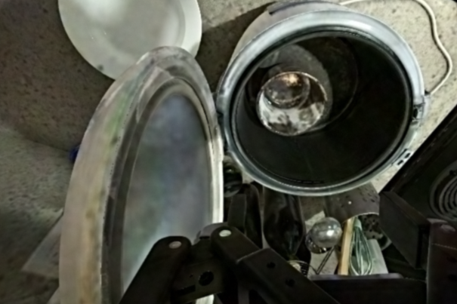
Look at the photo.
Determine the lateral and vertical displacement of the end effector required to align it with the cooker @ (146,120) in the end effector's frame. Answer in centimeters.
Left 9.7 cm, then up 4.7 cm
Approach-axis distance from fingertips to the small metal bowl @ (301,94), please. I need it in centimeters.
33.5 cm
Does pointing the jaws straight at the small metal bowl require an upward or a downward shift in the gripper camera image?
Up
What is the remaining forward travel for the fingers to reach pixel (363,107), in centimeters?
30.6 cm
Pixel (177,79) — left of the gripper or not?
Yes
